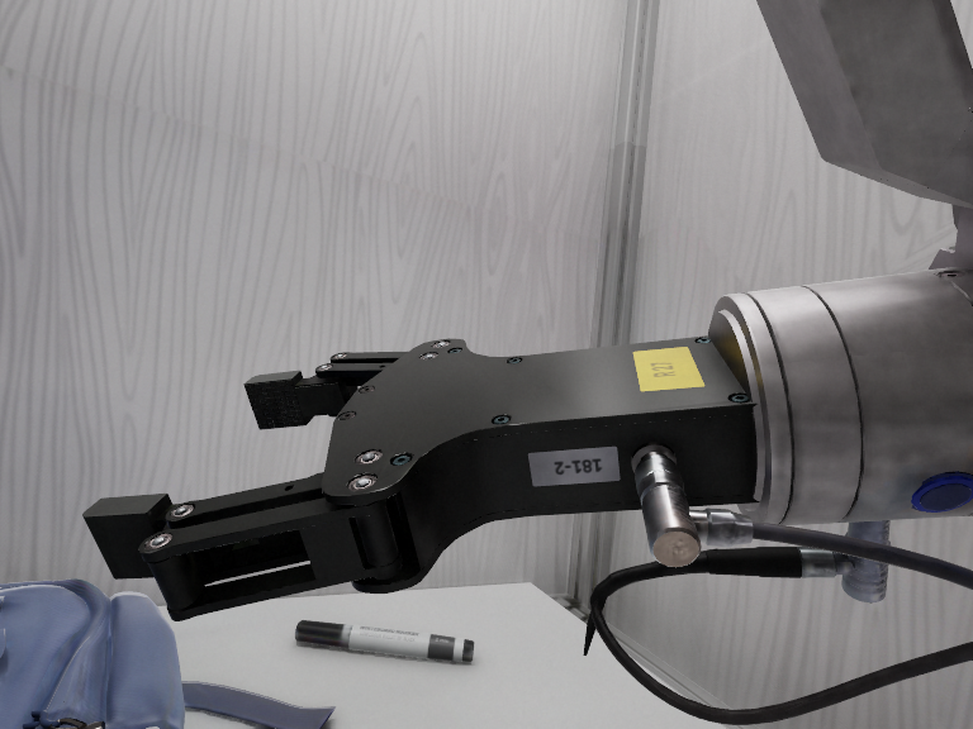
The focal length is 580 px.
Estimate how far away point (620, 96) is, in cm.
69.8
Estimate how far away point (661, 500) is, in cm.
10.9
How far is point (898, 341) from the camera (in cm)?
11.5
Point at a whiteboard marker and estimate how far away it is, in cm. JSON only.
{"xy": [373, 643], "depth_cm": 46.2}
